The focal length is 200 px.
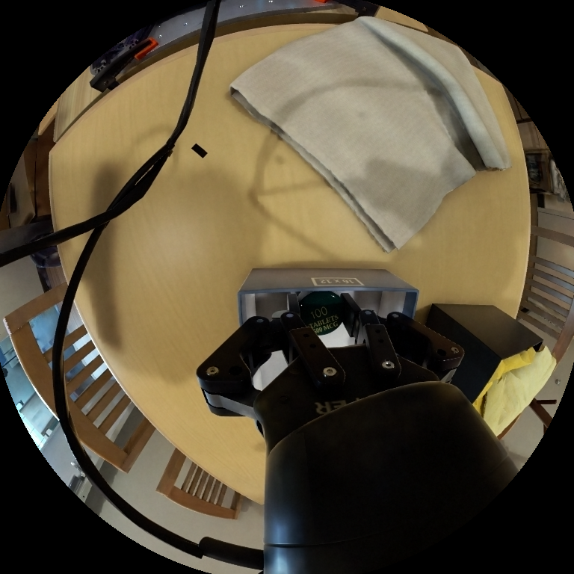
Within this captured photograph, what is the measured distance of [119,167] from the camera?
13.3 centimetres

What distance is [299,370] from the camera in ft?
0.27

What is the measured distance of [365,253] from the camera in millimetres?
171

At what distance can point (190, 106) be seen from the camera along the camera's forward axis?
2.54 inches

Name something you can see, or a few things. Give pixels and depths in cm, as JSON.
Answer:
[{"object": "beige-grey cloth", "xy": [370, 80], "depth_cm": 10.6}, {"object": "chair", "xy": [131, 455], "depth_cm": 29.0}]

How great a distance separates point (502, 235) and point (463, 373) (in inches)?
8.01

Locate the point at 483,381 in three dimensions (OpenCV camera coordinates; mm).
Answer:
(163, 79, 100)

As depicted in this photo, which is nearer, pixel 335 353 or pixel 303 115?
pixel 335 353

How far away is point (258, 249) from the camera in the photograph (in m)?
0.17

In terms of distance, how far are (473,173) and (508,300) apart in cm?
25.1

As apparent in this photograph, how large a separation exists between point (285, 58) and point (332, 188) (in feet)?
0.44

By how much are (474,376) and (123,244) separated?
358mm

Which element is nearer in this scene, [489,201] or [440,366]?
[440,366]

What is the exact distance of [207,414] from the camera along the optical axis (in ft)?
0.81

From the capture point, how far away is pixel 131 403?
1008 mm

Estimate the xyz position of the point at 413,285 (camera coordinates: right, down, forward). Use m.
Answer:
(0.130, -0.002, 0.183)

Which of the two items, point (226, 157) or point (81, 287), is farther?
point (81, 287)

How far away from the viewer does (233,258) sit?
0.17 m
